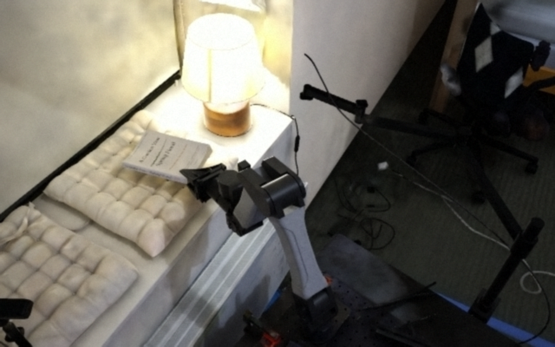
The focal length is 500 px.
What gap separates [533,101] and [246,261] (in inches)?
67.60

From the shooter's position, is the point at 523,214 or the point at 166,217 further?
the point at 523,214

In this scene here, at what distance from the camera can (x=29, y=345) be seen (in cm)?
101.4

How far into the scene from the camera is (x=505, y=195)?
2.546 meters

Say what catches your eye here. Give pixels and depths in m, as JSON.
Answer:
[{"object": "table lamp", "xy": [214, 72], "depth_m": 1.457}, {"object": "office chair", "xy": [487, 94], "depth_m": 2.210}]

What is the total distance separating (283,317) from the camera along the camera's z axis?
1218mm

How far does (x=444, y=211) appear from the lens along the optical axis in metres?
2.463

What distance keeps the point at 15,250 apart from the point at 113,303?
0.967ft

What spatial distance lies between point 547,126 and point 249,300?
4.921 feet

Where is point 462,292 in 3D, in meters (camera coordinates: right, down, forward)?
(0.789, 0.508, 2.147)

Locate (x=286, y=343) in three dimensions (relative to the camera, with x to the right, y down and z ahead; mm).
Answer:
(21, 397, 1172)

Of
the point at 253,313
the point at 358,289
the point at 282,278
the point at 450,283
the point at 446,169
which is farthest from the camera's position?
the point at 446,169

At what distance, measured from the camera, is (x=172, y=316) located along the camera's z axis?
1.449 metres

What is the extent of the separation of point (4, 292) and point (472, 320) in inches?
44.62

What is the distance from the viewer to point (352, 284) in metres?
1.301

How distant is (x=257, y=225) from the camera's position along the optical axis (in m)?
1.266

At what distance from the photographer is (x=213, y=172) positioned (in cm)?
134.6

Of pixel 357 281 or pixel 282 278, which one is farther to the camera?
pixel 282 278
